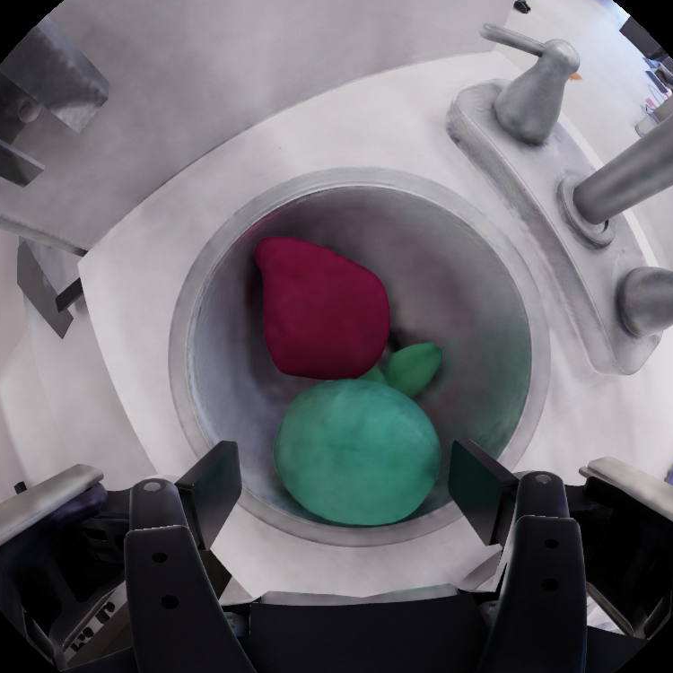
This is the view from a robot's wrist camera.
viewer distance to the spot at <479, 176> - 4.4 in
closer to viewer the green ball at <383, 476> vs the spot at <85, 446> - The green ball at <383, 476>
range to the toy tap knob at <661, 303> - 2.5 in
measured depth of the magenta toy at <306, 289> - 4.7 in
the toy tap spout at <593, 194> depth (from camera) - 3.0 in
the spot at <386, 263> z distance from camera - 6.2 in
